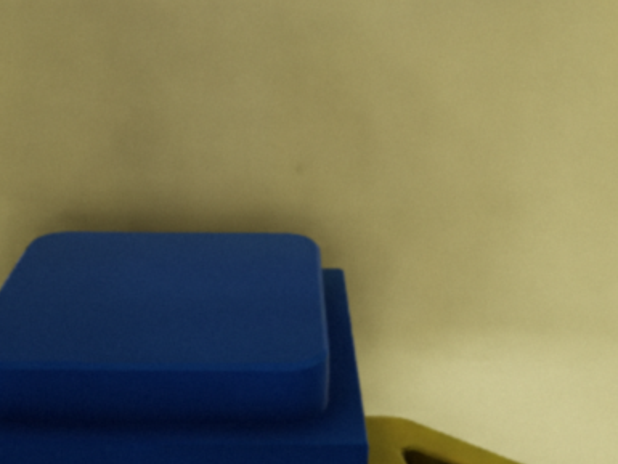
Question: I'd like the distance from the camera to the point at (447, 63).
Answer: 4.3 in.

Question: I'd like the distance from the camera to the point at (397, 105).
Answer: 4.3 in.

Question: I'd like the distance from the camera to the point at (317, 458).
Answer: 2.8 in.

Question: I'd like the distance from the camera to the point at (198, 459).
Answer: 2.8 in.

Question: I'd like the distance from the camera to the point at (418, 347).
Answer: 4.7 in.

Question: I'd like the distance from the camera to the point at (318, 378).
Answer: 2.9 in.

